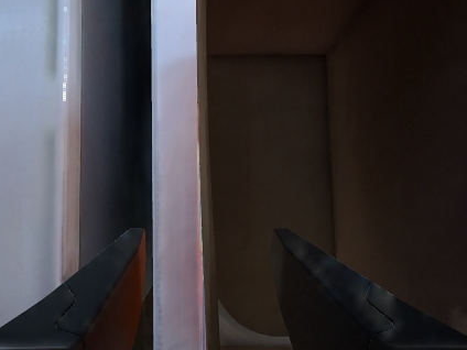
What's the vertical misalignment between the gripper heading and the spot at (382, 245), seen in the wrist cam? Reply in plain English. Answer: Nudge it 2.2 in down.
Tell me the distance from the camera to the spot at (382, 245). Reply in plain English. Answer: It's 8.6 in away.
What side-to-side motion aligns the claw with the spot at (382, 245)? Reply in plain English. Answer: 3.9 in to the right to line up with the spot at (382, 245).
Left/right offset of the spot at (292, 199) with respect to the end effector? Reply in plain English. Answer: Roughly 2.8 in to the right.
how far do I still have to push forward to be even with the spot at (292, 199)
Reply in plain English. Answer: The spot at (292, 199) is 6.6 in ahead.
